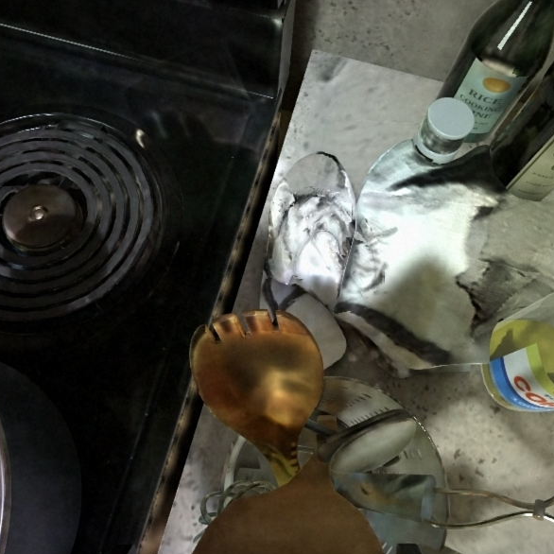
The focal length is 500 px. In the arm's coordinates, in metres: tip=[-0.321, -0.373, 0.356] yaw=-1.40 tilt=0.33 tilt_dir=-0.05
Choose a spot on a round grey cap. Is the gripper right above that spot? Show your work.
Round grey cap: pixel (448, 112)
Spot straight below the gripper: (259, 498)
Error right in the picture ≈ 0.160 m
Error up in the picture ≈ 0.321 m
Picture right, in the arm's axes = (cos(yaw), sin(yaw)) = (cos(-1.40), sin(-1.40)) = (0.170, -0.985)
Picture up, in the arm's axes = (-sin(yaw), cos(yaw)) = (0.985, 0.170)
Move = error right · picture right + error up · picture up = 0.160 · (0.170, -0.985) + 0.321 · (0.985, 0.170) = (0.343, -0.103) m
Target = tip + move = (-0.321, -0.373) + (0.343, -0.103) = (0.022, -0.476) m
Length of the move = √(0.343² + (-0.103)²) = 0.358 m
Lined up (within 0.02 m)? 0.358 ≥ 0.02, so no
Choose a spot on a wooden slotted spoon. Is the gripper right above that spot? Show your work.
Wooden slotted spoon: pixel (251, 400)
Spot straight below the gripper: (259, 498)
Error right in the picture ≈ -0.008 m
Error up in the picture ≈ 0.058 m
Picture right, in the arm's axes = (cos(yaw), sin(yaw)) = (cos(-1.40), sin(-1.40)) = (0.170, -0.985)
Picture up, in the arm's axes = (-sin(yaw), cos(yaw)) = (0.985, 0.170)
Move = error right · picture right + error up · picture up = -0.008 · (0.170, -0.985) + 0.058 · (0.985, 0.170) = (0.056, 0.018) m
Target = tip + move = (-0.321, -0.373) + (0.056, 0.018) = (-0.265, -0.355) m
Length of the move = √(0.056² + 0.018²) = 0.059 m
Lined up (within 0.02 m)? 0.059 ≥ 0.02, so no
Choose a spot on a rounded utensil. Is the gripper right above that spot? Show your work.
Rounded utensil: pixel (359, 450)
Spot straight below the gripper: (259, 498)
Error right in the picture ≈ 0.050 m
Error up in the picture ≈ 0.035 m
Picture right, in the arm's axes = (cos(yaw), sin(yaw)) = (cos(-1.40), sin(-1.40)) = (0.170, -0.985)
Picture up, in the arm's axes = (-sin(yaw), cos(yaw)) = (0.985, 0.170)
Move = error right · picture right + error up · picture up = 0.050 · (0.170, -0.985) + 0.035 · (0.985, 0.170) = (0.043, -0.043) m
Target = tip + move = (-0.321, -0.373) + (0.043, -0.043) = (-0.278, -0.416) m
Length of the move = √(0.043² + (-0.043)²) = 0.061 m
Lined up (within 0.02 m)? 0.061 ≥ 0.02, so no
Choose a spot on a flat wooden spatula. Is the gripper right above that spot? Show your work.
Flat wooden spatula: pixel (255, 527)
Spot straight below the gripper: (259, 498)
Error right in the picture ≈ -0.005 m
Error up in the picture ≈ 0.008 m, after correcting for the viewing angle (in raw pixels, the point is below the landing spot)
Picture right, in the arm's axes = (cos(yaw), sin(yaw)) = (cos(-1.40), sin(-1.40)) = (0.170, -0.985)
Picture up, in the arm's axes = (-sin(yaw), cos(yaw)) = (0.985, 0.170)
Move = error right · picture right + error up · picture up = -0.005 · (0.170, -0.985) + 0.008 · (0.985, 0.170) = (0.007, 0.006) m
Target = tip + move = (-0.321, -0.373) + (0.007, 0.006) = (-0.314, -0.367) m
Length of the move = √(0.007² + 0.006²) = 0.009 m
Lined up (within 0.02 m)? 0.009 < 0.02, so yes
